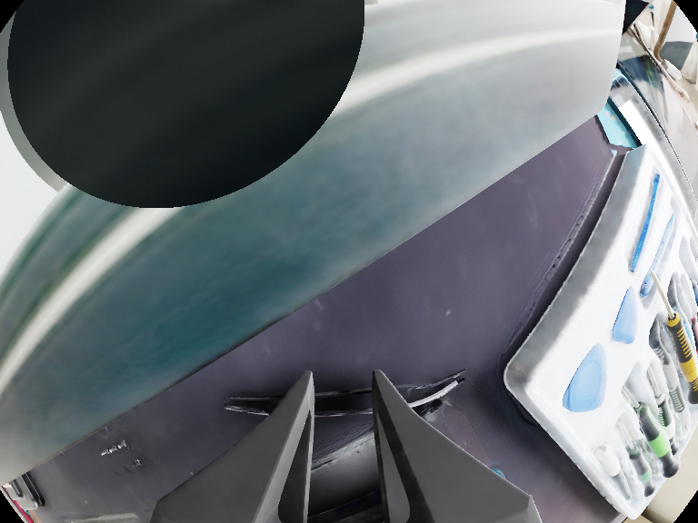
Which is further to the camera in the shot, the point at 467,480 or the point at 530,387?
the point at 530,387

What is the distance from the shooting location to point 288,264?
0.075 ft

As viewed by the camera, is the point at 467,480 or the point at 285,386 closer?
the point at 467,480

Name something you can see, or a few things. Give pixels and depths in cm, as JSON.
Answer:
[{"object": "small blue pry pick", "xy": [627, 311], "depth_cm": 9.3}]

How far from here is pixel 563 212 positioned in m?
0.12

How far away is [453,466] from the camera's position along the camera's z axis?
0.147ft

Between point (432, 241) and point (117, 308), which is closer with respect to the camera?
point (117, 308)

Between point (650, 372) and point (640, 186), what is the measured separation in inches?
4.35

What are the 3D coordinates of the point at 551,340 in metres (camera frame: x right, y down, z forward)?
(0.082, 0.032, 0.094)

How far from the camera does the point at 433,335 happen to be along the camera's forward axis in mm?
113

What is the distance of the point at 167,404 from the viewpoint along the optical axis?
10.8 cm

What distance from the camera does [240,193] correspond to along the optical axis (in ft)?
0.05

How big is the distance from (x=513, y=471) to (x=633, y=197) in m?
0.16

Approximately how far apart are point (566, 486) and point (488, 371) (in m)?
0.12

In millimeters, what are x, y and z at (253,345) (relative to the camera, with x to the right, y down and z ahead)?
(-40, 35, 112)

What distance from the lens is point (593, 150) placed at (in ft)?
0.41

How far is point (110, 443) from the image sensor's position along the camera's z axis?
10.3 cm

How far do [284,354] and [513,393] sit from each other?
10.3 centimetres
